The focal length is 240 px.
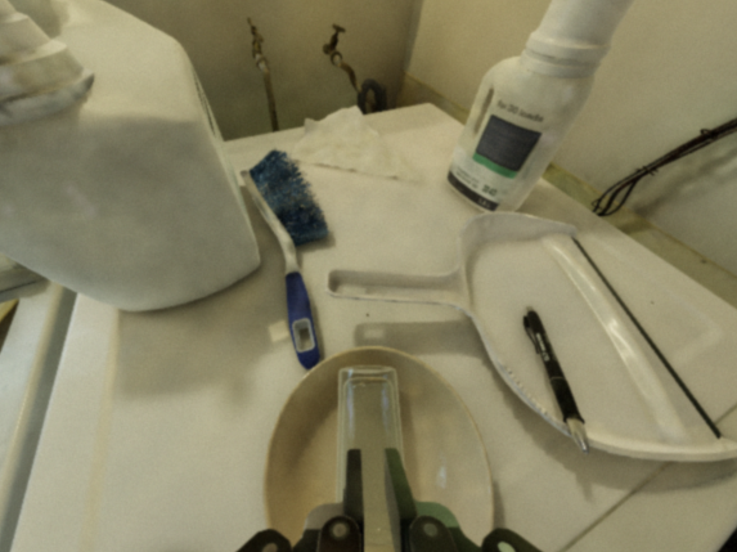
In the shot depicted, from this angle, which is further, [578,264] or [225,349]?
[578,264]

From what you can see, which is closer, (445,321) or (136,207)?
(136,207)

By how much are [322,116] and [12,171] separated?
31.29 inches

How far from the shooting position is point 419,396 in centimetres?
21.0

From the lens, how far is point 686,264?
0.405 metres

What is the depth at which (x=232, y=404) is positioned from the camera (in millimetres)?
213

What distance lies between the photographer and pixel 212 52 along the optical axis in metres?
0.521

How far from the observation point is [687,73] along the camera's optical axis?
0.340m

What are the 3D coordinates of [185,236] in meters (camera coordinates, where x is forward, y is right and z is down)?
(0.190, -0.154, -0.034)

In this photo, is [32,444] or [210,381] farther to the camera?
[32,444]

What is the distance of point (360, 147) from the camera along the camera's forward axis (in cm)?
44.7

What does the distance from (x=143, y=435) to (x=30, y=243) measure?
6.52 inches

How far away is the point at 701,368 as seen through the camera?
0.263 metres

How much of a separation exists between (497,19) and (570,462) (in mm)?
740

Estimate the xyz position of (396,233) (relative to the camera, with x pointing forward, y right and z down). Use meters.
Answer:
(0.340, 0.036, -0.061)

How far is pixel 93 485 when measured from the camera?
0.175 metres

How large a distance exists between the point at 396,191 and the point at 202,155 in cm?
28.7

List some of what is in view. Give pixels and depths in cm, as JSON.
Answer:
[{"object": "white dustpan", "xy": [621, 366], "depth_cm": 25.6}, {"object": "crumpled white cloth", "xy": [323, 139], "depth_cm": 45.2}, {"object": "black pen", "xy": [547, 354], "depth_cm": 22.1}, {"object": "white detergent bottle", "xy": [522, 125], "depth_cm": 27.6}]
